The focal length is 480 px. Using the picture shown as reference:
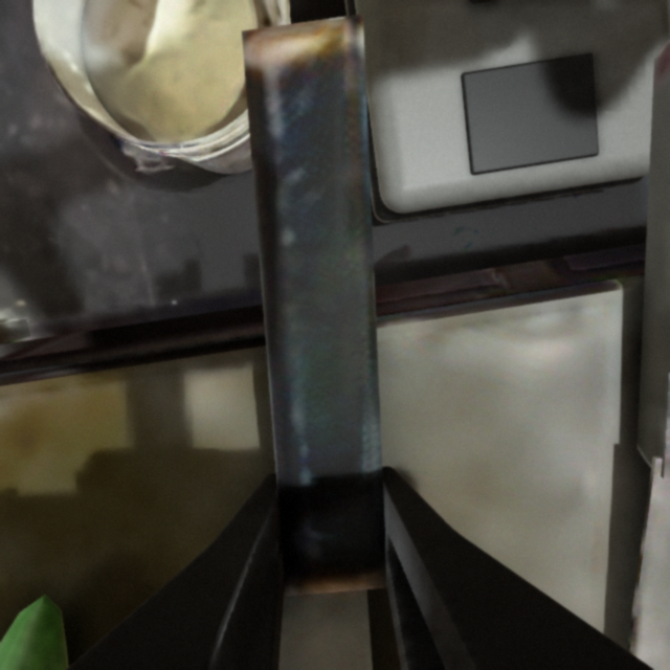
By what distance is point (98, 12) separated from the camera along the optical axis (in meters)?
0.640

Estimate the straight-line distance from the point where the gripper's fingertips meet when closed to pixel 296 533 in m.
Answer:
0.015

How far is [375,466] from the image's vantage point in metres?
0.098

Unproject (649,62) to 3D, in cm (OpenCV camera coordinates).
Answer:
(47.6, -41.3, 72.7)

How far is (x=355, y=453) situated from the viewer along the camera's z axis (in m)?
0.096

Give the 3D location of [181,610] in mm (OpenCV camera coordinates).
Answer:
(-19, 34, 58)

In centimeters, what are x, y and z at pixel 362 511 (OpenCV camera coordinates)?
(0.6, 3.6, 9.9)

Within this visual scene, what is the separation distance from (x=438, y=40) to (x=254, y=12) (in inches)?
10.73

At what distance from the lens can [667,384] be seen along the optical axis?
0.354 ft

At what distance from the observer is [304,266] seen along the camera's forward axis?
0.089 meters

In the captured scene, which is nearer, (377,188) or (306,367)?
(306,367)

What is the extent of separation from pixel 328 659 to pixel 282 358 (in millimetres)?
76

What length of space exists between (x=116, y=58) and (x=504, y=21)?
1.835 feet

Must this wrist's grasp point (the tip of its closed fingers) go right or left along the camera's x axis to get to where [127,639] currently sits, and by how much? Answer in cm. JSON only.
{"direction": "left", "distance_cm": 2.2}

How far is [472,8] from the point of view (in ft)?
2.334

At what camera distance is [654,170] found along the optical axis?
10.8 cm

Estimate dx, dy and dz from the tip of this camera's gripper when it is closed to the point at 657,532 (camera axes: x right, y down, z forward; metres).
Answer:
(0.079, 0.011, 0.004)

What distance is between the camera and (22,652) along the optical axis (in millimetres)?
111

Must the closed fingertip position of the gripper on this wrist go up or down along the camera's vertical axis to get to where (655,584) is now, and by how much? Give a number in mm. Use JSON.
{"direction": "down", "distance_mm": 25}

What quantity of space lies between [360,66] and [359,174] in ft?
0.059

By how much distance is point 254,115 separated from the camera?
85 mm

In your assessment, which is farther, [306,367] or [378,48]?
[378,48]

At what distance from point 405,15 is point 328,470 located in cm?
80.1

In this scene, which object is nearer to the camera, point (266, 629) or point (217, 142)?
point (266, 629)

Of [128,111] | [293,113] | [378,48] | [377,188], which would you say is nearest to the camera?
[293,113]

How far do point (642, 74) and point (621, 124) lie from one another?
0.075m

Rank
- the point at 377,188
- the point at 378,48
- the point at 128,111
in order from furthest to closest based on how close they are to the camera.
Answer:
the point at 377,188, the point at 378,48, the point at 128,111
